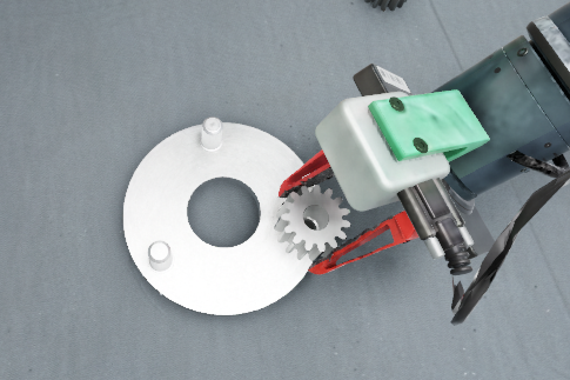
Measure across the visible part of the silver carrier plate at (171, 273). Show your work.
Actual size ≈ 13.1 cm
Edges: (207, 117), (223, 316)
Apparent size = sqrt((223 - 207)^2 + (316 - 117)^2) = 200 px
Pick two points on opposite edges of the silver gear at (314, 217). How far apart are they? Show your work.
Actual size ≈ 4.4 cm
Edges: (286, 241), (341, 196)
Apparent size = sqrt((341 - 286)^2 + (241 - 196)^2) = 71 px
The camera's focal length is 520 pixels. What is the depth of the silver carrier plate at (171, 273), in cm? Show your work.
Depth = focal length * actual size / apparent size = 520 * 13.1 / 200 = 34.1 cm
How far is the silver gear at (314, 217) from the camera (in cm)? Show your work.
Depth = focal length * actual size / apparent size = 520 * 4.4 / 71 = 32.2 cm
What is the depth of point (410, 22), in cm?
44.3
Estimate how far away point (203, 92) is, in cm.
40.3
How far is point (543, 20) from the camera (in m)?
0.230
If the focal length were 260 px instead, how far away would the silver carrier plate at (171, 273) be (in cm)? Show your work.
Depth = focal length * actual size / apparent size = 260 * 13.1 / 200 = 17.0 cm
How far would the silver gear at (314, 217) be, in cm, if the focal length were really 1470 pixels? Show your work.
Depth = focal length * actual size / apparent size = 1470 * 4.4 / 71 = 91.1 cm
